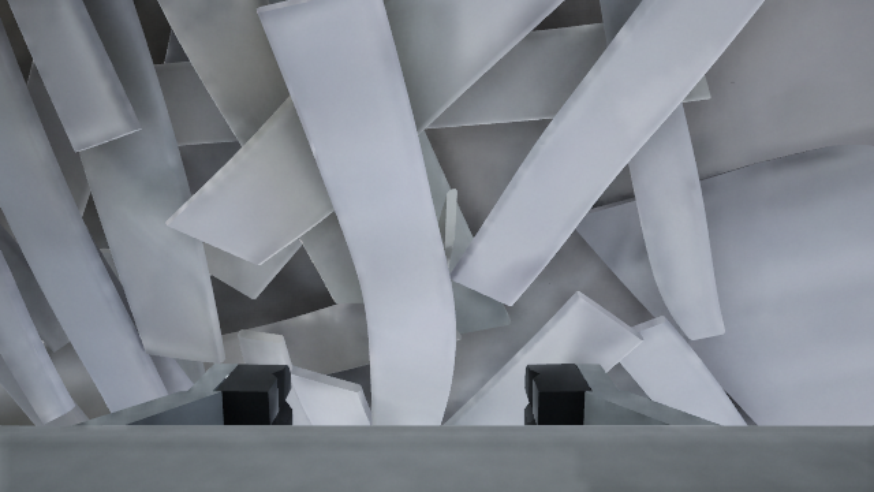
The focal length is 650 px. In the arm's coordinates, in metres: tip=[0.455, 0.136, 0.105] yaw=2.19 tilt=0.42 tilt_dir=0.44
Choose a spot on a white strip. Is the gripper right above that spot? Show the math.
White strip: at (407, 254)
Spot straight below the gripper: (435, 225)
Offset right in the image ≈ -0.008 m
Offset up in the image ≈ -0.010 m
Image right, in the arm's axes = (cos(yaw), sin(yaw)) = (cos(2.19), sin(2.19)) = (-0.580, 0.814)
Image up, in the arm's axes = (-sin(yaw), cos(yaw)) = (-0.814, -0.580)
Move = offset right × image right + offset up × image up = -0.008 × (-0.580, 0.814) + (-0.010) × (-0.814, -0.580) = (0.013, -0.001) m
New position = tip + move = (0.455, 0.136) + (0.013, -0.001) = (0.468, 0.135) m
Distance to move = √(0.013² + (-0.001)²) = 0.013 m
Lined up (within 0.02 m)? 0.013 < 0.02, so yes
